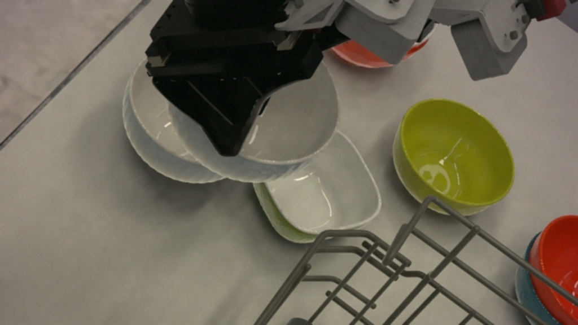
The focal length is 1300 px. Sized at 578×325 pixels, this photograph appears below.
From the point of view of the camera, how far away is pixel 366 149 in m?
1.168

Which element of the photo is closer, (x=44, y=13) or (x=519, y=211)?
(x=44, y=13)

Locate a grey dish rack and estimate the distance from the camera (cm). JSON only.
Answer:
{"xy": [302, 265], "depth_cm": 86.2}

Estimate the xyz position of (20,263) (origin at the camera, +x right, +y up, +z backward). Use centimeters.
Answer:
(-19.9, -7.5, -96.2)

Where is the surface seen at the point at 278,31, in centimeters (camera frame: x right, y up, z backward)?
(-0.5, 6.7, -66.9)

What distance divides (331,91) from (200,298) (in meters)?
0.224

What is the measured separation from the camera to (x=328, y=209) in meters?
1.102

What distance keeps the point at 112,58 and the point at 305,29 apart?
45.4 centimetres

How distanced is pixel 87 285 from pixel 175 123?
0.201 meters

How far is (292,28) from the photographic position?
665mm

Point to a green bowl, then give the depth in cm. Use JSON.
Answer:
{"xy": [442, 164], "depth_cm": 118.7}

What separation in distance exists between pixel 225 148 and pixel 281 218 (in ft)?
0.871

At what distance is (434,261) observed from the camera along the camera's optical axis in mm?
1125

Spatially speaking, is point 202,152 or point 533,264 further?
point 533,264

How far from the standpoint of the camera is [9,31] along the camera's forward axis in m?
1.073

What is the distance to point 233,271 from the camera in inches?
40.72

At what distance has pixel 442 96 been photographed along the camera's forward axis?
1.246m

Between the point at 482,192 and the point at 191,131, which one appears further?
the point at 482,192

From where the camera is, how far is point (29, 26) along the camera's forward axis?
108.4 centimetres
